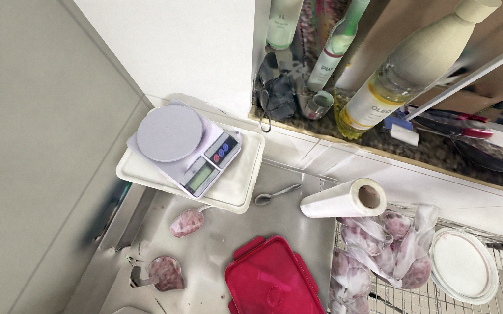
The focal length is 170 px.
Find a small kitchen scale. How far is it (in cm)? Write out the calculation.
Location: (202, 153)
Endpoints: (146, 115), (221, 174)
Span in pixels = √((221 − 146)² + (174 − 115)²) = 95 px
Physical span ≈ 20.9 cm
Depth = focal length × physical span / span in pixels = 170 × 20.9 / 95 = 37.4 cm
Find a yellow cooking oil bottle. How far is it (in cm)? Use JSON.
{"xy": [447, 39], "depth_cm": 21.9}
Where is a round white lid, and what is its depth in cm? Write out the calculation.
Location: (459, 253)
Endpoints: (455, 299), (471, 234)
Span in pixels = √((471 − 455)² + (299 − 234)²) = 67 px
Physical span ≈ 26.4 cm
Depth = focal length × physical span / span in pixels = 170 × 26.4 / 67 = 67.0 cm
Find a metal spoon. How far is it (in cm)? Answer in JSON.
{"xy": [259, 200], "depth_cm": 59.4}
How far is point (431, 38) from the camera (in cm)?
22.8
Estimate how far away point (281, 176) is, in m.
0.63
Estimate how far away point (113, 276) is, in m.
0.49
